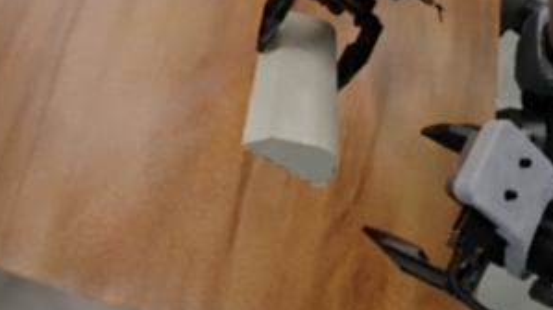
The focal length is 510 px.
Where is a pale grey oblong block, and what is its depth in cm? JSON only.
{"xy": [282, 89], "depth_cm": 36.1}
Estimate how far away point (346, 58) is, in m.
0.436
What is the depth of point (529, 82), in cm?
64.8
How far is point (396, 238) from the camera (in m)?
0.330
